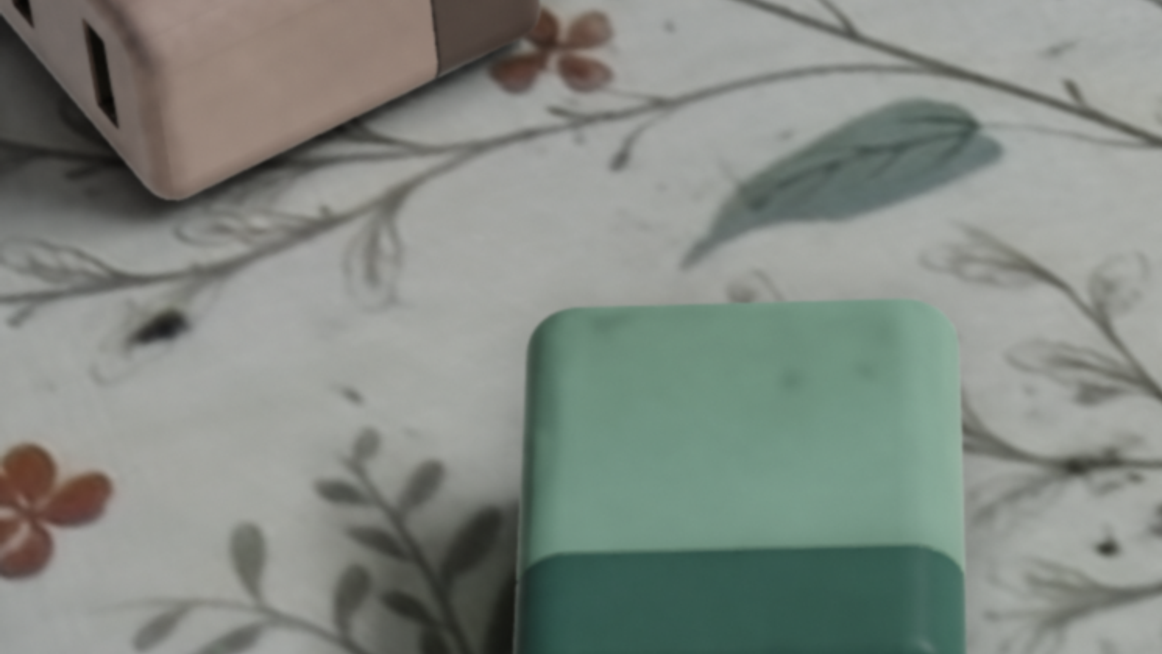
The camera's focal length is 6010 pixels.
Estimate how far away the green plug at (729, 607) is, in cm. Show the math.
True size ≈ 4.0 cm
Edges: (514, 613), (965, 602)
Apparent size = √((965 − 514)² + (613 − 602)²) = 451 px
Depth = focal length × true size ÷ apparent size = 6010 × 4.0 ÷ 451 = 53.3 cm
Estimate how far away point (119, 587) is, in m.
0.577
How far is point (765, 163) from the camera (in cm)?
61.3
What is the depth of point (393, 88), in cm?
61.5
